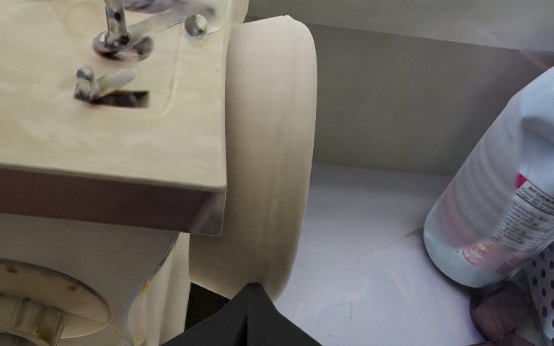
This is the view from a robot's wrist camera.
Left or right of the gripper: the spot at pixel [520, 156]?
right
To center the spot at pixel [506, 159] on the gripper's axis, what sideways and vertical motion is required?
right: 156 mm, then down: 15 mm
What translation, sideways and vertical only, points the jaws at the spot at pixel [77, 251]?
left: 58 mm, then up: 13 mm
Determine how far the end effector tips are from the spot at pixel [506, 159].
about 234 mm
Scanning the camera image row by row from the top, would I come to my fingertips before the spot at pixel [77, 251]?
no
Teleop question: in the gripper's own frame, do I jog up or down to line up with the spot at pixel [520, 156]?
down
